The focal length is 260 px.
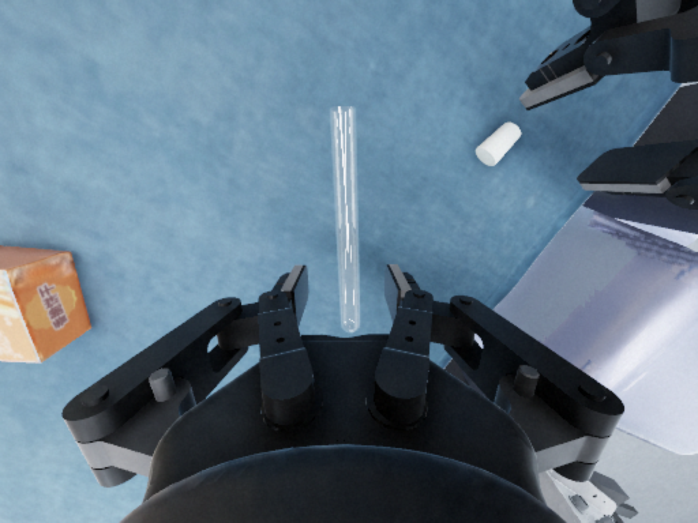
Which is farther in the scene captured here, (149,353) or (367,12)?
(367,12)

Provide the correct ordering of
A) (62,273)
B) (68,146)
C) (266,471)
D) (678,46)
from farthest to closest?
(62,273) > (68,146) > (678,46) > (266,471)

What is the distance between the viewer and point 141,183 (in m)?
0.22

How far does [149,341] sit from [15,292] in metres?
0.11

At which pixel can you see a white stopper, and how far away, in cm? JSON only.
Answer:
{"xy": [507, 135], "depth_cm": 19.1}

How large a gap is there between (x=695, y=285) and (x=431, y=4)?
1.101 feet

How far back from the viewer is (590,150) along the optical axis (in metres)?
0.21

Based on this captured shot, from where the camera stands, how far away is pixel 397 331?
8.0 centimetres

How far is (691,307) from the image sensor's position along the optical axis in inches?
9.34

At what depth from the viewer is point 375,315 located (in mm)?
265

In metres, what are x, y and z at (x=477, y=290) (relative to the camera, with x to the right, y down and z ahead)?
(0.129, 0.029, 0.256)

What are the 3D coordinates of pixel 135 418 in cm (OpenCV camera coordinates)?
(-5.5, 4.1, 6.6)

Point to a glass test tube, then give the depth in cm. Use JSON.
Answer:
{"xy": [351, 290], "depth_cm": 23.2}

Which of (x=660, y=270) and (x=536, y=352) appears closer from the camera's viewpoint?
(x=536, y=352)

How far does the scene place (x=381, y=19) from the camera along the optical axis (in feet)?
0.59

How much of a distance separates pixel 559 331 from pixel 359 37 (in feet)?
1.26

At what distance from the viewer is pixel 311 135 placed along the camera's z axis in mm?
205

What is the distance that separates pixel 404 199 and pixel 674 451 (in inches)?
17.81

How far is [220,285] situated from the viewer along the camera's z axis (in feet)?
0.82
